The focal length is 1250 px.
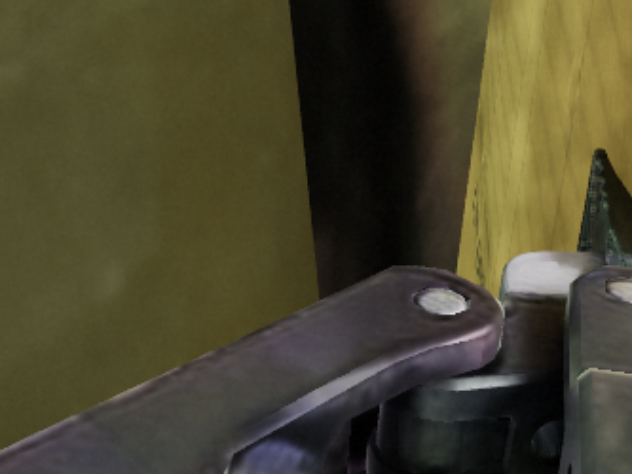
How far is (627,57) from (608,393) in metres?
0.07

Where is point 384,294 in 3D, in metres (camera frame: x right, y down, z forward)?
(0.006, 0.005, 0.116)

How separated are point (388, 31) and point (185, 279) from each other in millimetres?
111

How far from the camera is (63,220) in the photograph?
0.32m

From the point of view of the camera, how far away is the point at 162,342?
365 mm

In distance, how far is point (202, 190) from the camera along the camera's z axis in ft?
1.22

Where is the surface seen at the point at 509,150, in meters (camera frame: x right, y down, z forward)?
(0.042, -0.019, 0.268)

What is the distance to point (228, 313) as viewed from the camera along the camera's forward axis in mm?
393

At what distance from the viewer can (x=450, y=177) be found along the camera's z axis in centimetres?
42.2

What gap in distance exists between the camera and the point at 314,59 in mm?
440

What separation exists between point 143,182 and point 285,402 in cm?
25.3

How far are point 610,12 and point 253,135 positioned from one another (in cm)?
23.5

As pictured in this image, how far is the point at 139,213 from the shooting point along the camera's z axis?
1.138 feet

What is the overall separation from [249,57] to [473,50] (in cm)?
7.2

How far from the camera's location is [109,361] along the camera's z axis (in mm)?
345

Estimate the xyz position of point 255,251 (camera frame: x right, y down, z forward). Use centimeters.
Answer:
(-1.9, 0.5, 40.1)

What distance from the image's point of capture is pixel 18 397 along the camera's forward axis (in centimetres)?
31.6
